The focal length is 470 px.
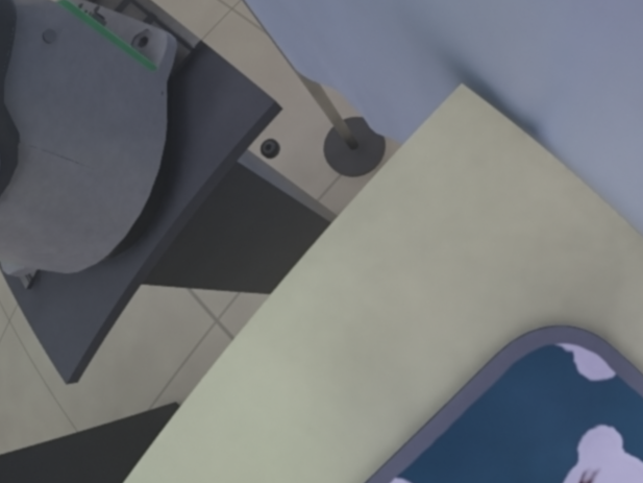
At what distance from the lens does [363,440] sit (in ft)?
0.724

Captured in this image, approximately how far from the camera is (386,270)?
22.9 centimetres

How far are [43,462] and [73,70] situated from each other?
715 mm

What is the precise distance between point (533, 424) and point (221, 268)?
0.359 meters

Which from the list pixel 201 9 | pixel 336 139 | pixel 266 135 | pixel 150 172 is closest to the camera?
pixel 150 172

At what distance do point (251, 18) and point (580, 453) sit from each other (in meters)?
1.266

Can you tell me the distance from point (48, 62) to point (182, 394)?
1.038 m

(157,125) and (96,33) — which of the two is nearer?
(96,33)

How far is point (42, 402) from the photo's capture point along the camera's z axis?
1.237 metres

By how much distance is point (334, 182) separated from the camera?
1.038 metres

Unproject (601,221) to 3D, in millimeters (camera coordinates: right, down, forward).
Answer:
(137, -12, 200)

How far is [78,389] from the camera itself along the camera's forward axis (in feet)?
3.909

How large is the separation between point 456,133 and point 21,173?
21.1cm

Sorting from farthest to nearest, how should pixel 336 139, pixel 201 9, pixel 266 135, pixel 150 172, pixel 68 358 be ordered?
pixel 201 9 > pixel 266 135 > pixel 336 139 > pixel 68 358 > pixel 150 172

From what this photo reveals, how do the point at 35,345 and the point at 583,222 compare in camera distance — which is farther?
the point at 35,345

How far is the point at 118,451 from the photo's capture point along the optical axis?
31.20 inches

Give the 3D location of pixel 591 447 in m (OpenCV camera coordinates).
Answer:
(0.128, 0.100, 0.182)

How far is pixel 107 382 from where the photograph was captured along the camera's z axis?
1160 millimetres

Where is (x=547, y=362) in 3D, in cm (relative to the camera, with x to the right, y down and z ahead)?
(10.5, 5.7, 19.5)

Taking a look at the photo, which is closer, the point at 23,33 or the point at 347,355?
the point at 23,33

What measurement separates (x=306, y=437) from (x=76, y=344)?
0.553ft

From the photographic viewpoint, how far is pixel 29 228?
8.05 inches

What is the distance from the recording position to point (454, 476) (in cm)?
20.0
